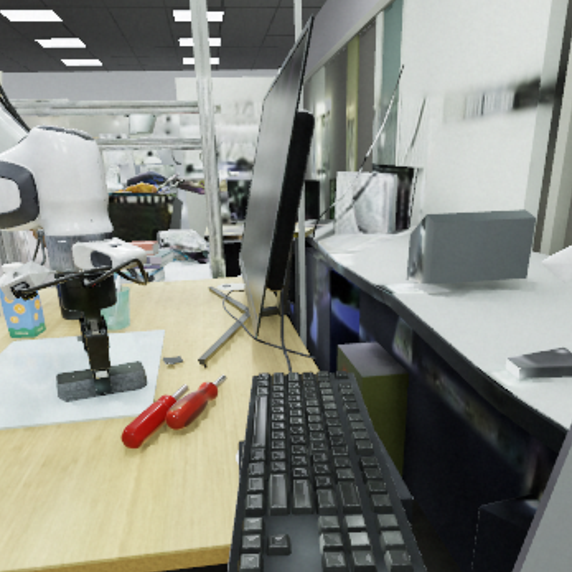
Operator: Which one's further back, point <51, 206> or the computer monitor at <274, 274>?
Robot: The computer monitor at <274, 274>.
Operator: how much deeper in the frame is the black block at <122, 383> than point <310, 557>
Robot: ~40.7 centimetres.
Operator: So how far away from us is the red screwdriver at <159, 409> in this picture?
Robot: ~61.6 centimetres.
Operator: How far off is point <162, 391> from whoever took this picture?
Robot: ~73.9 centimetres.
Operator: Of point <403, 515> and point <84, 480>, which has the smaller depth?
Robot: Point <403, 515>.
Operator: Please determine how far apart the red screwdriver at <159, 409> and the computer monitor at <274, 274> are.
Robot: ~33.0 centimetres.
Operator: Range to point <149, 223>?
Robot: ~234.0 centimetres.
